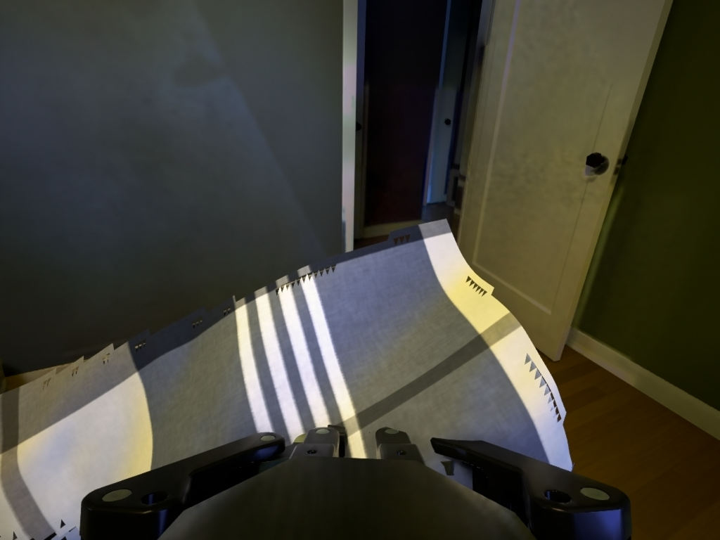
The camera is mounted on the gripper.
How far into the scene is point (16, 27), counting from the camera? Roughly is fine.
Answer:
1.1 metres or so.
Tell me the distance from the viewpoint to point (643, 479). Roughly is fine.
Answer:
It's about 1.2 metres away.
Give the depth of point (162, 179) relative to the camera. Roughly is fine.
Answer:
Around 1.4 metres.
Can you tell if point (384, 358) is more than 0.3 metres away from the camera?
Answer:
No.
